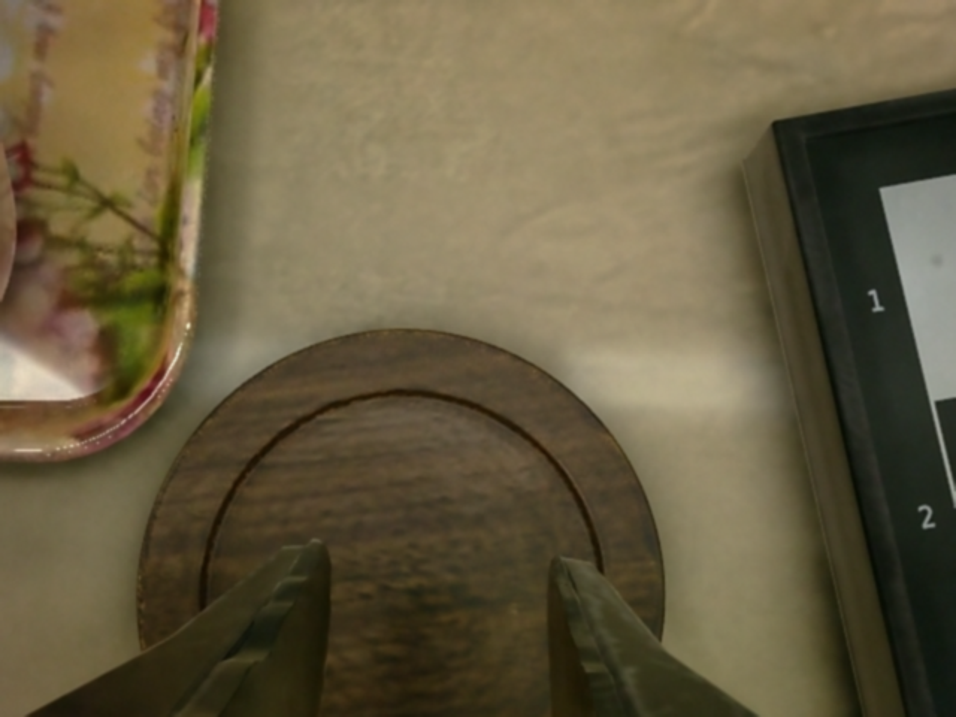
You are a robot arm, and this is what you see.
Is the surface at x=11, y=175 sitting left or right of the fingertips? Left.
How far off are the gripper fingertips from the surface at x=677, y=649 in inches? 2.9 in.
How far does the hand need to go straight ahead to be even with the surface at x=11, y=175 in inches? 3.3 in.
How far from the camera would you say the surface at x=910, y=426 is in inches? 7.1 in.
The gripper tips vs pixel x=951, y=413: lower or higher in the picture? Lower.
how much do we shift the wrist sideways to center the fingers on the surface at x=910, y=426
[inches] Right: 2.9 in.
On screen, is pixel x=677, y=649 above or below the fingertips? Below.
